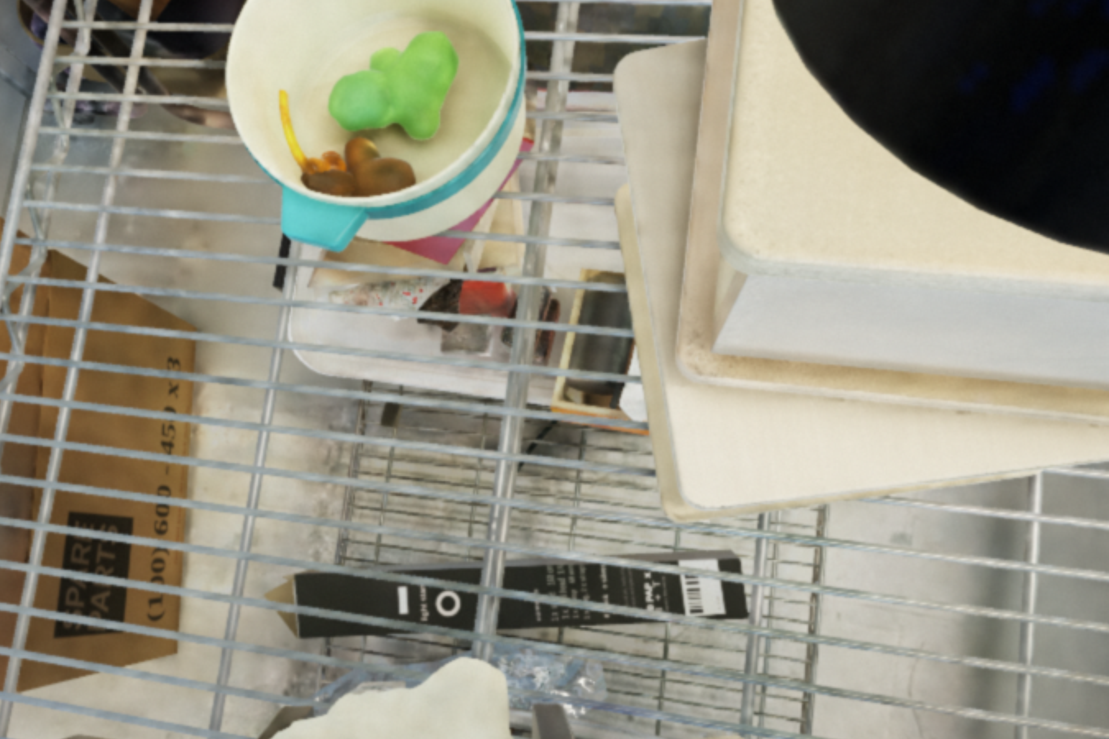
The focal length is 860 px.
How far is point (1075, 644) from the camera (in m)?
0.972
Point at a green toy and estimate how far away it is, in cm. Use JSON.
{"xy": [386, 89], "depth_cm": 38.1}
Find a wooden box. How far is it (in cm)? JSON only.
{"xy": [819, 462], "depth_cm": 25.2}
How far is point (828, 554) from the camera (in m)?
1.028
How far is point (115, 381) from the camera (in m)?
1.006
